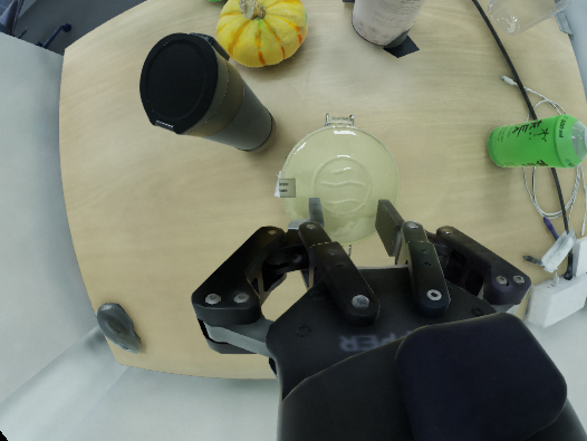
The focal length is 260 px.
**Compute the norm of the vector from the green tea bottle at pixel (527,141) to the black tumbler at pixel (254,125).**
I'd say 33.6 centimeters.

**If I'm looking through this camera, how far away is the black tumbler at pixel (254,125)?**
Maybe 23.6 centimeters.

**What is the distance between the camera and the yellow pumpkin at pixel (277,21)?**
25.6 centimeters or so.

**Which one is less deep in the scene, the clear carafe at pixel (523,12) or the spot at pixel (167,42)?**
The closer one is the spot at pixel (167,42).

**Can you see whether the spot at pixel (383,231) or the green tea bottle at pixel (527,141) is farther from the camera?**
It's the green tea bottle at pixel (527,141).

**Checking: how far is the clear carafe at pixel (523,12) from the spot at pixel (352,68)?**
Straight line: 32.5 centimeters.

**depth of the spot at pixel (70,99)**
Roughly 35.9 centimeters.

